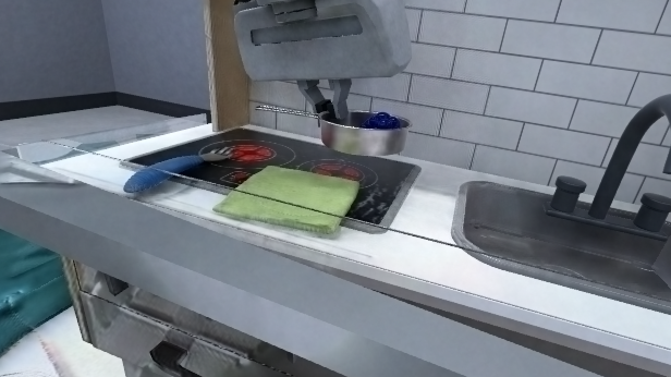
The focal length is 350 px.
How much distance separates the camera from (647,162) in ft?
1.243

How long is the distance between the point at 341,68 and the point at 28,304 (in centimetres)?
89.1

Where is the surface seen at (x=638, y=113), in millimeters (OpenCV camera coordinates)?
(268, -65, 282)

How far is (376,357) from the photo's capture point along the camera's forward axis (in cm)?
11.0

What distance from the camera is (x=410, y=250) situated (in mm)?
268

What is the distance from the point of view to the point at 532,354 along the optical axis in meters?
0.106

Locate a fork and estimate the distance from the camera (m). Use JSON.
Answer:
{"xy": [172, 163], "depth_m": 0.347}

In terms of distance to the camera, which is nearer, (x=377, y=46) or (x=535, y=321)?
(x=535, y=321)

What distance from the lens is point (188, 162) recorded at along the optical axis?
14.22 inches

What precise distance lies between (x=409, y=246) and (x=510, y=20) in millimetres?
305

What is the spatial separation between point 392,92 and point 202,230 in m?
0.370

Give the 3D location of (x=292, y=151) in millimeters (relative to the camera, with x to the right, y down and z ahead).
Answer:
(-50, -45, 455)

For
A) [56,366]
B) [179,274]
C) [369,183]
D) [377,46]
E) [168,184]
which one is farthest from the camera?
[56,366]

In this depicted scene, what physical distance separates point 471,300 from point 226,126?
423mm

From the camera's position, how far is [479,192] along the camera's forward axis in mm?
409

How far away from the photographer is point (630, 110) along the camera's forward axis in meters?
0.370

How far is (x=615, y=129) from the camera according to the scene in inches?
15.01

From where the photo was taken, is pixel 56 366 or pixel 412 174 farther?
pixel 56 366

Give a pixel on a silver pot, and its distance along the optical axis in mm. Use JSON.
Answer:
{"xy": [356, 140], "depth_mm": 337}
